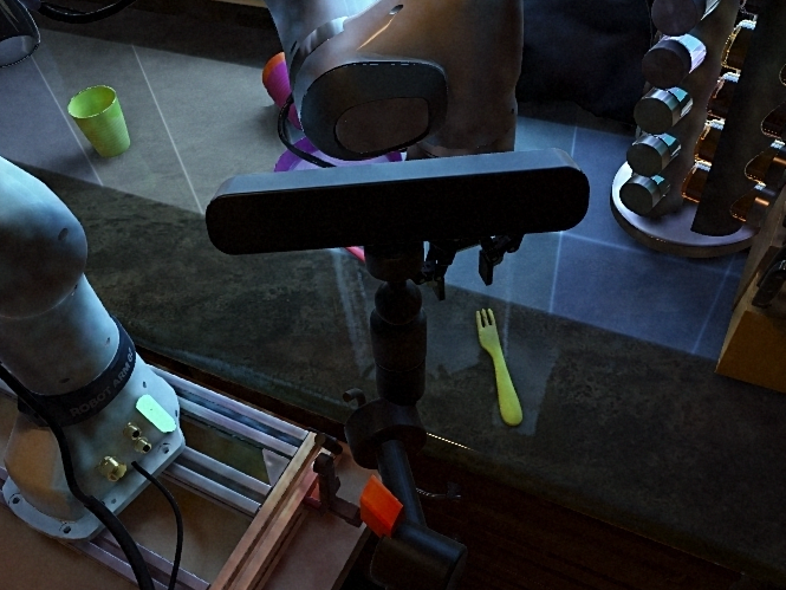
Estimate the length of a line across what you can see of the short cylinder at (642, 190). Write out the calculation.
Real span: about 4.2 cm
Endpoints: (630, 178), (655, 203)
Span in the image = sqrt((655 - 630)^2 + (203 - 178)^2) = 35 px
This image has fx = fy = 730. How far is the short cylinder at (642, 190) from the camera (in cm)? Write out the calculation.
Distance = focal length * real span / span in the image = 730 * 4.2 / 35 = 87.6 cm
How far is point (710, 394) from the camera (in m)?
0.76
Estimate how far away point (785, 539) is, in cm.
66.7
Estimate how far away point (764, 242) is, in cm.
68.8
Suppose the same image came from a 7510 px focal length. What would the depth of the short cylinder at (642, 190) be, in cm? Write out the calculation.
Distance = focal length * real span / span in the image = 7510 * 4.2 / 35 = 901.2 cm
